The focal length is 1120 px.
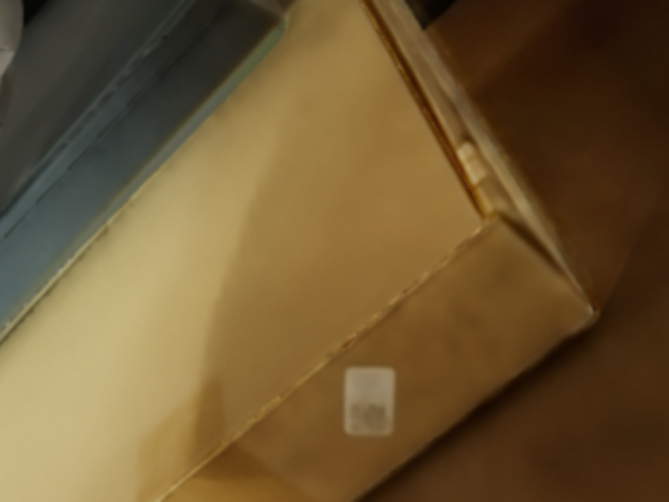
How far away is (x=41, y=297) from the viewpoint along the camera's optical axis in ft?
2.093

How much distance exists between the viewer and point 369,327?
0.441 m

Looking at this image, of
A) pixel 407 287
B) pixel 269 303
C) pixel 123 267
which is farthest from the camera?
pixel 123 267

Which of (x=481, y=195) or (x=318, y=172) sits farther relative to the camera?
(x=318, y=172)

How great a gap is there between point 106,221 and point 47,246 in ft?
0.122

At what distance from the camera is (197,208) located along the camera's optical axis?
566 mm

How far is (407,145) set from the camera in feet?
1.555

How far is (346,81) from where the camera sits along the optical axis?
52.8 centimetres

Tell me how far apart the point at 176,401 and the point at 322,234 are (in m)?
0.101

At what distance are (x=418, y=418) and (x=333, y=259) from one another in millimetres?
74

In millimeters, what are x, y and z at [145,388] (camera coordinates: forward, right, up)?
(520, -89, -65)

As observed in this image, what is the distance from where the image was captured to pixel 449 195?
0.441 meters

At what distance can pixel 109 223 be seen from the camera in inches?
24.36

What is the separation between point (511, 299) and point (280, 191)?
133 millimetres

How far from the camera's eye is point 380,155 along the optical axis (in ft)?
1.586

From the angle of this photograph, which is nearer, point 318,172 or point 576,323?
point 576,323

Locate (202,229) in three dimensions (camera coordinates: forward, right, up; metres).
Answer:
(0.553, -0.065, 0.011)
